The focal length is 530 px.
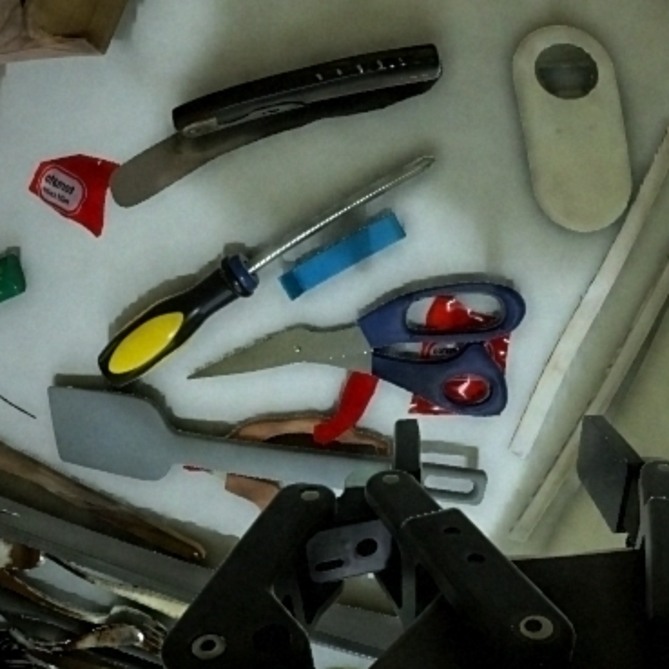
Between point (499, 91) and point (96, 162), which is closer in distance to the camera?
point (499, 91)

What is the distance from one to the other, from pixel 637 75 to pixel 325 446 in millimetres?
258

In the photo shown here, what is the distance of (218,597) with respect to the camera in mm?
79

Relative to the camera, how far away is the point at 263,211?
258mm

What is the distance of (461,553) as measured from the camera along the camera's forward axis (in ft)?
0.26

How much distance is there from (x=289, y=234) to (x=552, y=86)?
0.14 meters

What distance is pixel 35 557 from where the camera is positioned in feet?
1.05

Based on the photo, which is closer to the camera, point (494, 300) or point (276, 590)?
point (276, 590)

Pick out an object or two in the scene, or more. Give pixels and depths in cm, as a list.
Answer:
- grey spatula (96, 419): 28.5 cm
- scissors (336, 352): 26.7 cm
- white oblong utensil (564, 160): 22.5 cm
- red sachet (446, 314): 25.8 cm

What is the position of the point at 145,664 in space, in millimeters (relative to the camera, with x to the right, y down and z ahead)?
(-153, 242, 334)

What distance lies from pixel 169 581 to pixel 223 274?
0.18 m

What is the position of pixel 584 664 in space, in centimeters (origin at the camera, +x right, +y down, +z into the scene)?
(3.5, 4.6, 5.9)

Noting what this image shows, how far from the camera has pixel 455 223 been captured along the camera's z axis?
0.25 metres

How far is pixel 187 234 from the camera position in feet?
0.87

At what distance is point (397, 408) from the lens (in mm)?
277

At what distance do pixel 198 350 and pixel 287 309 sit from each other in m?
0.06

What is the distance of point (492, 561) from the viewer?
0.253 feet

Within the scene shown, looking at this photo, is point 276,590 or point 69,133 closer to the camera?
point 276,590
